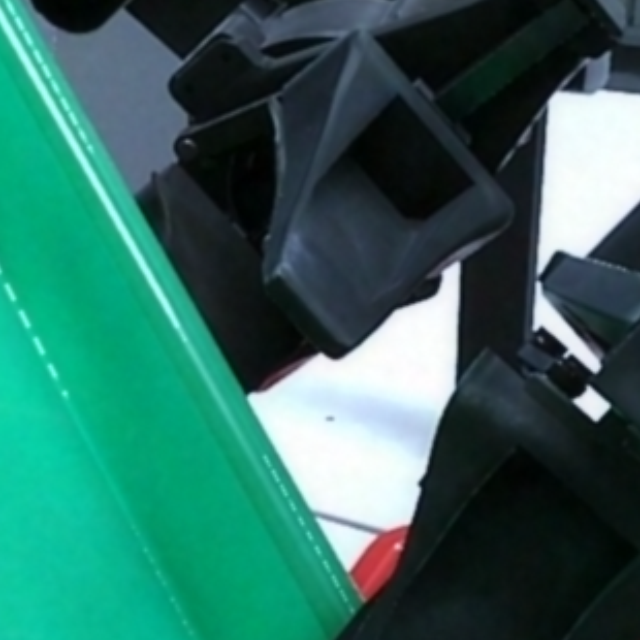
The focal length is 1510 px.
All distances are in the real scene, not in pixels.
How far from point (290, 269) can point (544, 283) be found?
1.78 inches

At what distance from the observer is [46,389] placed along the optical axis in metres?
0.276

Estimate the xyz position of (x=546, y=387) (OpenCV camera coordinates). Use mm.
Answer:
(35, 11, 240)

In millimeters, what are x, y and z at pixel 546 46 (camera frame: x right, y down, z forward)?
(46, -56, 319)

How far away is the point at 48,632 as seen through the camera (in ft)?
0.792

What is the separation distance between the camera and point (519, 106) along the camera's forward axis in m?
0.335

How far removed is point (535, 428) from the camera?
23.9 centimetres

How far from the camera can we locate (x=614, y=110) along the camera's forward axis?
4.406ft

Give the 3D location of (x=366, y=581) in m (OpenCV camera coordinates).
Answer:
(0.021, 0.120, 0.696)

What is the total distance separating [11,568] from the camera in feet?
0.797

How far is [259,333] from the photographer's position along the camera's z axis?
1.090 ft

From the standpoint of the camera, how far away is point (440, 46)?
0.332 m

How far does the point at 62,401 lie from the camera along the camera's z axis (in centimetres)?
27.8

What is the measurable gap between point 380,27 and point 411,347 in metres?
0.634
